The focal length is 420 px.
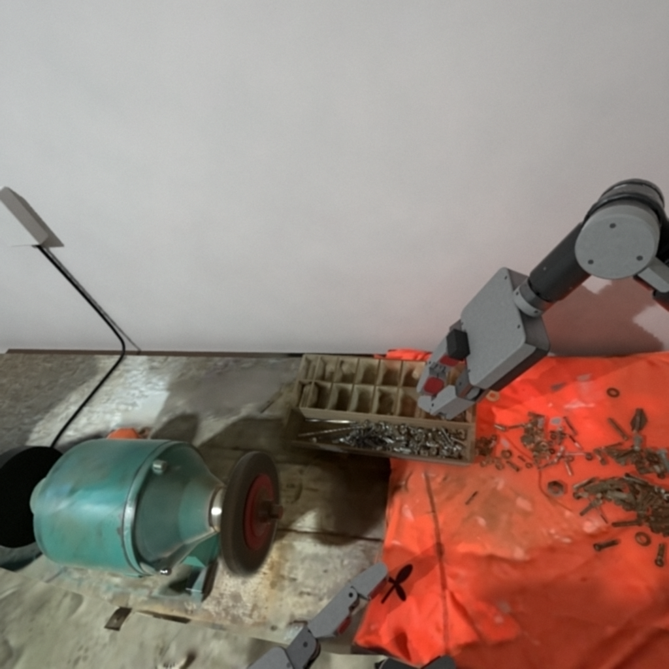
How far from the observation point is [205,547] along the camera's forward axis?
0.679 m

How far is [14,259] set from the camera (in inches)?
35.43

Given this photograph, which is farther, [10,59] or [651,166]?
[10,59]

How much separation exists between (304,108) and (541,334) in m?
0.421

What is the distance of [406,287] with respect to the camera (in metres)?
0.764

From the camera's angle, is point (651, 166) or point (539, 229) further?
point (539, 229)

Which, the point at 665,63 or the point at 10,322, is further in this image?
the point at 10,322

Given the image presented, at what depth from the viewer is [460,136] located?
543 mm

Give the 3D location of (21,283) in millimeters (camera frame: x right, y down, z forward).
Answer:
(-722, -118, 962)

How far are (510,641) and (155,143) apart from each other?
0.860 metres

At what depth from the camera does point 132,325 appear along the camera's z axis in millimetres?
1018

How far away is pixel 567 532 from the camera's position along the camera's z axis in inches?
24.46

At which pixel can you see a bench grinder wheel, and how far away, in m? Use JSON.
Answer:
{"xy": [244, 492], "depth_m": 0.534}

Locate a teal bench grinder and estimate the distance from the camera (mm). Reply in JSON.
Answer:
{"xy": [147, 487], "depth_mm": 543}

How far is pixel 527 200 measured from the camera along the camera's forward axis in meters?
0.594

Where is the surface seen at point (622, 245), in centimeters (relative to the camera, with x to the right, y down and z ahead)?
(24.4, -7.6, 35.4)

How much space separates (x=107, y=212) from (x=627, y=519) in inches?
38.68

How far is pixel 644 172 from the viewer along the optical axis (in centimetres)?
53.8

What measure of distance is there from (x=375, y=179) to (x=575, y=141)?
25.8 cm
